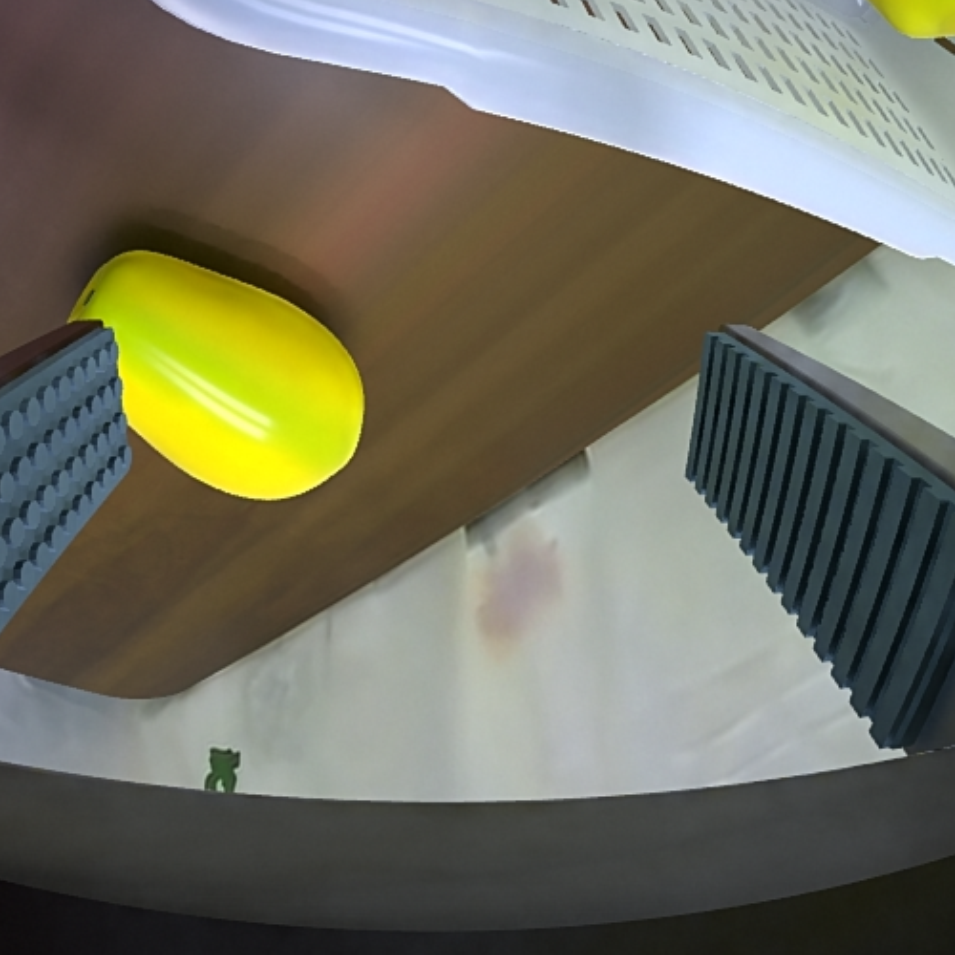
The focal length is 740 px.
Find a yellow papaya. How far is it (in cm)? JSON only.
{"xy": [184, 373], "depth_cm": 21.0}
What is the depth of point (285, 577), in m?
0.42
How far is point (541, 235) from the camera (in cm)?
25.7
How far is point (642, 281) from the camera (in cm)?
28.0
